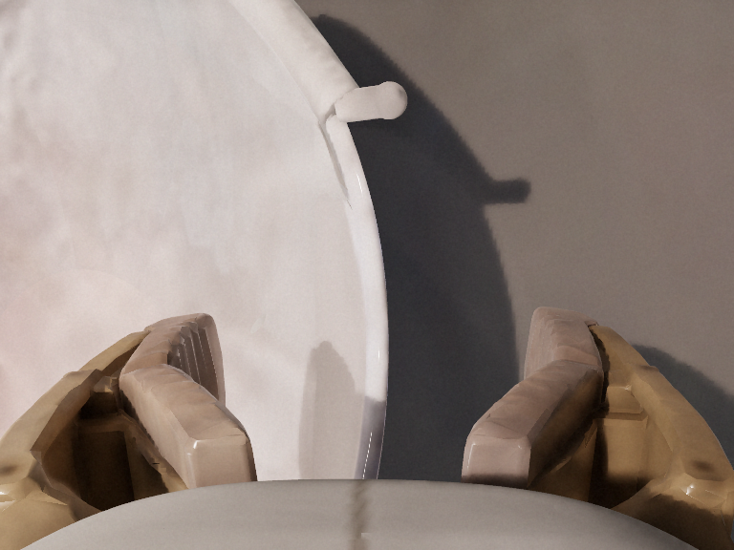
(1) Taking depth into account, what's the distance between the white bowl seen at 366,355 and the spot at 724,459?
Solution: 0.095m.
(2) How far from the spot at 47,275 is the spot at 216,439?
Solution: 0.229m.
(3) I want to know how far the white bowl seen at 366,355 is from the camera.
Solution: 0.180m.
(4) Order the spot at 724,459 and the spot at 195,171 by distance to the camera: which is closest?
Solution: The spot at 724,459.
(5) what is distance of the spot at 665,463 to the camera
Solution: 0.115m.
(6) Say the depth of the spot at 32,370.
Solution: 0.301m.
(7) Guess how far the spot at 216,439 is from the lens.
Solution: 0.099m.
